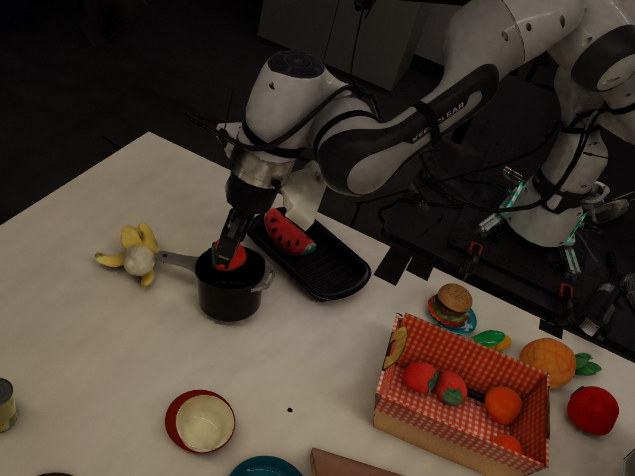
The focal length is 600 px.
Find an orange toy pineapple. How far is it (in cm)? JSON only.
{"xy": [560, 371], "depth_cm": 103.1}
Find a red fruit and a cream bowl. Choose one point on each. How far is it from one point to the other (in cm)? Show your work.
Red fruit: at (450, 395), depth ≈ 96.0 cm
Cream bowl: at (193, 424), depth ≈ 83.9 cm
Offset across the image ≈ 38.6 cm
Depth offset = 96.0 − 83.9 = 12.1 cm
Total distance = √(offset across the image² + depth offset²) = √(38.6² + 12.1²) = 40.5 cm
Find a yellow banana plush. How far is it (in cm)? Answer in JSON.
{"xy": [139, 255], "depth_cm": 97.5}
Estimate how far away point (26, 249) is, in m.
1.01
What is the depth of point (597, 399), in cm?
98.9
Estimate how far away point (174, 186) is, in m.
1.23
